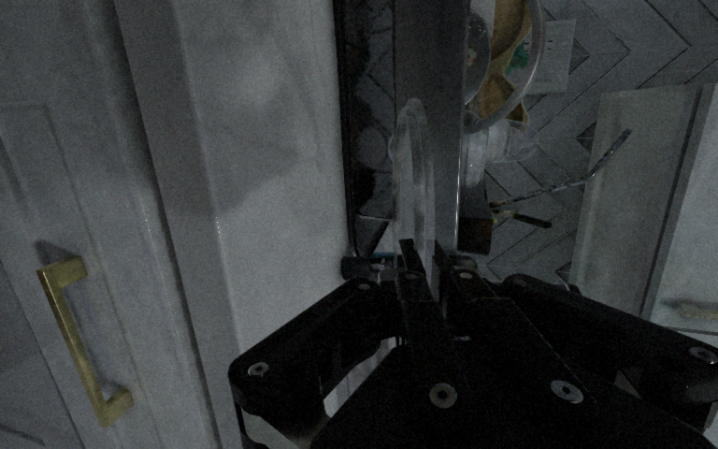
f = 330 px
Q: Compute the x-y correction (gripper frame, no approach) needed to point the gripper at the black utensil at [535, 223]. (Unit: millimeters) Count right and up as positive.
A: +176, -54
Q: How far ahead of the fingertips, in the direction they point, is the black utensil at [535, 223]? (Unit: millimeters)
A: 198
